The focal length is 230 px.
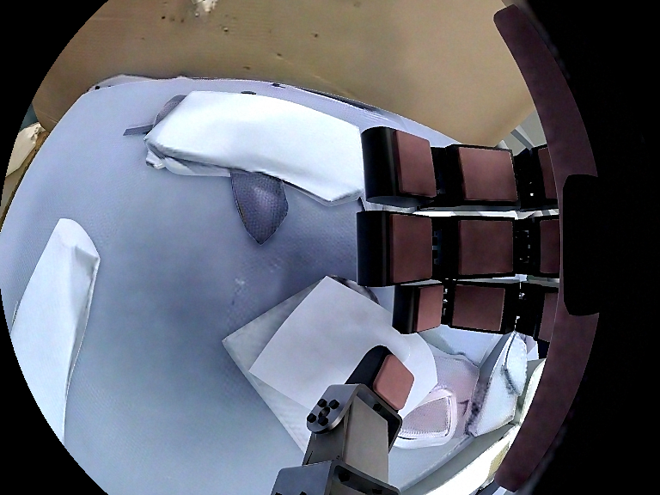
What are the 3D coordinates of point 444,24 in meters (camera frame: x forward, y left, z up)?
(0.161, -0.143, 0.278)

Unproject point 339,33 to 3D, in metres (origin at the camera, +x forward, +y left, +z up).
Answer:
(0.190, -0.012, 0.256)

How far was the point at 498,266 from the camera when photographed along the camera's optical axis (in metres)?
0.083

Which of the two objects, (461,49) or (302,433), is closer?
(302,433)

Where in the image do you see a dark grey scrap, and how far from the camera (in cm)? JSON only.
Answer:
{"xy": [252, 200], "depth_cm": 16.3}

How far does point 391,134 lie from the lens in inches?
2.85

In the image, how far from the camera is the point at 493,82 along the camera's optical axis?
0.227m

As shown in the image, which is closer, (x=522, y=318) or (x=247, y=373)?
(x=522, y=318)

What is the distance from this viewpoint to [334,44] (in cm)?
20.4

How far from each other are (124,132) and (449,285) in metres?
0.317

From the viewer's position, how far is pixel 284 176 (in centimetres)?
17.8

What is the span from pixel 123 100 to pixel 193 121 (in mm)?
169

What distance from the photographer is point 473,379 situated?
0.165 meters

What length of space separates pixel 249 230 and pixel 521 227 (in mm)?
168

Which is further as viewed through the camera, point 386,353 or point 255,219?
point 255,219

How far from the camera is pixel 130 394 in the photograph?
3.36 inches

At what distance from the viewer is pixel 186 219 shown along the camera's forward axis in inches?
5.73

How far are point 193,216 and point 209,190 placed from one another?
1.03 inches
